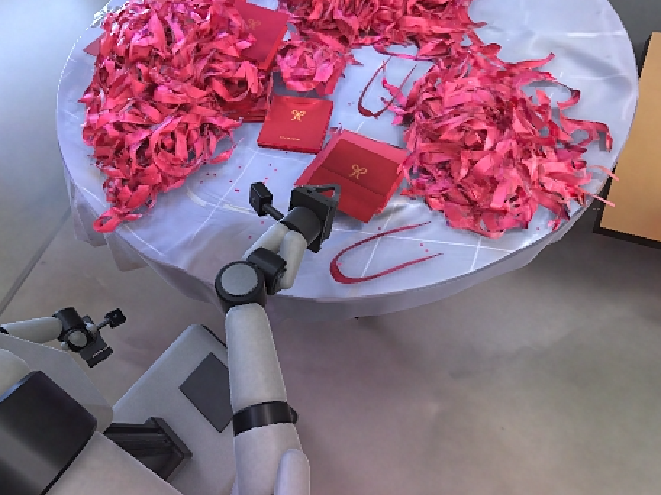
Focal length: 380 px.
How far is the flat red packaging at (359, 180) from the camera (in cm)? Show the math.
True span ~ 13.7 cm
Opposite edges: (326, 158), (384, 196)
Apparent span = sqrt((384 - 326)**2 + (196 - 158)**2) = 69 px
Depth = focal length * true span / apparent span = 380 * 13.7 / 69 = 75.4 cm
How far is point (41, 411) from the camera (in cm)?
24.9
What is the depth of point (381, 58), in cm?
92.9
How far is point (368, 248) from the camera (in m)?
0.703
